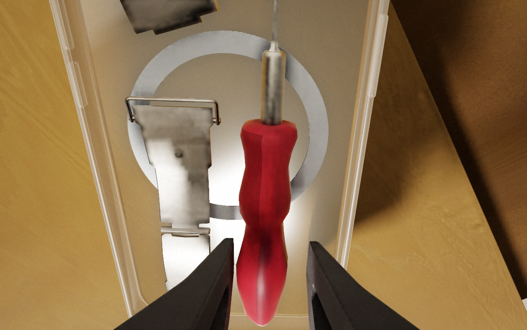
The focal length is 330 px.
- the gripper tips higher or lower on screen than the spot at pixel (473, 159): lower
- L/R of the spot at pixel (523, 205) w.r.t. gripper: right
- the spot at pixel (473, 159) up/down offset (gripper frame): up 2.2 centimeters
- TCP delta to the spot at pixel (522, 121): right 9.5 centimeters, then up 3.7 centimeters, then forward 3.2 centimeters
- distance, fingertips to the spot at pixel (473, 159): 9.0 centimeters
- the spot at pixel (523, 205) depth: 14.2 centimeters
